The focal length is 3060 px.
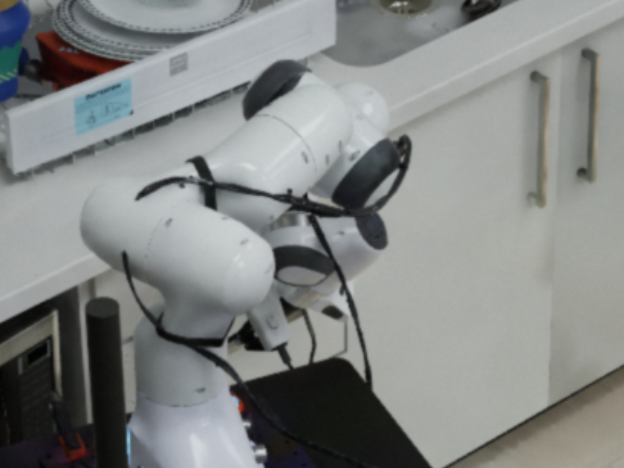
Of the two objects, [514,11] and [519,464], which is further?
[519,464]

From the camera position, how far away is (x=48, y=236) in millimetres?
4219

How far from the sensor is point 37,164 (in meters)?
4.302

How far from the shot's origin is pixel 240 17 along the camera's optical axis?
4.694 m

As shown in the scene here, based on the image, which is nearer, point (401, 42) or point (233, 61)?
point (233, 61)

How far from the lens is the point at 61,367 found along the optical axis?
4393 millimetres

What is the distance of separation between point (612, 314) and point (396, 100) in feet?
2.661

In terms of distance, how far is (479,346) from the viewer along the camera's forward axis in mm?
4921

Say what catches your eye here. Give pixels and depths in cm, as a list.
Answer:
- white dish rack (302,35): 450.0 cm
- dark shiny utensil (471,6): 497.6 cm

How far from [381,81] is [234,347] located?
45.4 cm

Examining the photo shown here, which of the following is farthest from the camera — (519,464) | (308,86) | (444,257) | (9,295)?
(519,464)

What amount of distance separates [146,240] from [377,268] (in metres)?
1.198

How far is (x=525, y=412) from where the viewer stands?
5.088 meters

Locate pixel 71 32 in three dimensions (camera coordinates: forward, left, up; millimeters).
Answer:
(4482, 353, 295)

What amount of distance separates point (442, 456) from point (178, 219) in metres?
1.586

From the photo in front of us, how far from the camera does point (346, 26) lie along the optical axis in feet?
16.191

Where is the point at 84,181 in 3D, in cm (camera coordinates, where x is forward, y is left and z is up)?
(433.0, 32.2, 7.5)

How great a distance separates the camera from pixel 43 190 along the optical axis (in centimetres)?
431.2
